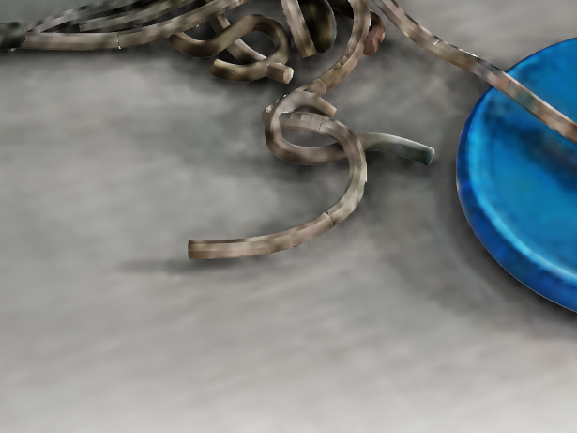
Prompt: How far does the camera sit from the tangled brown rope near (188, 21)? Answer in a sentence.
Response: The scene depth at the tangled brown rope near (188, 21) is 603 millimeters.

Prompt: Range to pixel (383, 329)? Answer in a sentence.
Response: The z-distance from the camera to pixel (383, 329) is 531 millimeters.

Prompt: What is the direct line distance between the tangled brown rope near (188, 21) and pixel (415, 215)? Answer in a sentence.
Response: The Euclidean distance from the tangled brown rope near (188, 21) to pixel (415, 215) measures 93 millimeters.

Prompt: Pixel (88, 189) is how far from the camera? Answer in a sentence.
Response: Pixel (88, 189) has a depth from the camera of 570 millimeters.

